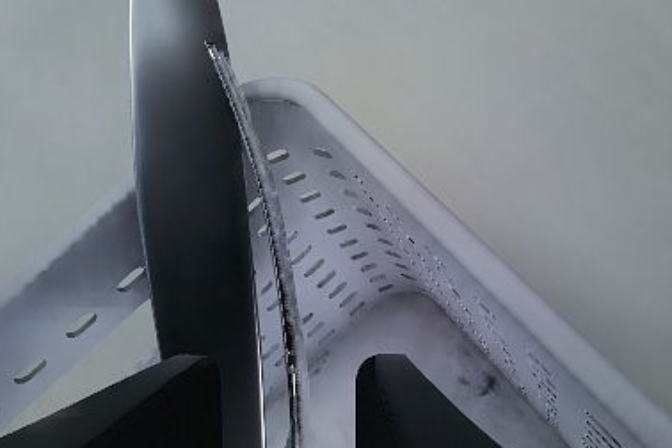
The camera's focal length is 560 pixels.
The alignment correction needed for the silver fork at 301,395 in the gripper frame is 0.001 metres to the right and 0.001 metres up.
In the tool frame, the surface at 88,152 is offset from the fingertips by 0.107 metres to the left, 0.026 metres up and 0.173 metres forward.
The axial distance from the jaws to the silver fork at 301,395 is 0.006 metres.
